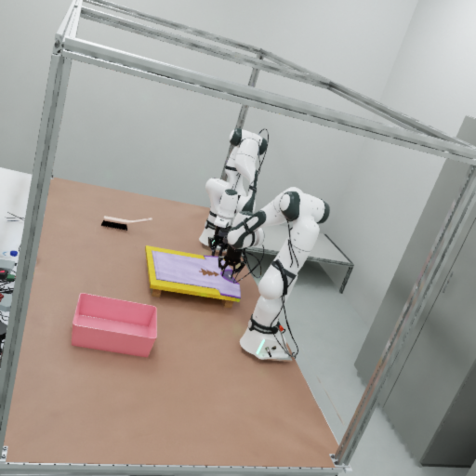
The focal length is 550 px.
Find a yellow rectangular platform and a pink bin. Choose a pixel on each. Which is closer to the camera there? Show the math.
Yellow rectangular platform: pixel (155, 290), depth ≈ 258.6 cm
Pink bin: pixel (111, 323), depth ≈ 229.1 cm
Comparison: 229.1 < 258.6
Closer: pink bin
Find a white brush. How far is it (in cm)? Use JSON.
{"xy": [106, 221], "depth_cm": 314.9}
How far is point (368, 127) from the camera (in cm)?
138.6
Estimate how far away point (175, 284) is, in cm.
261.9
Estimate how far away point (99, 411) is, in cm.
181.6
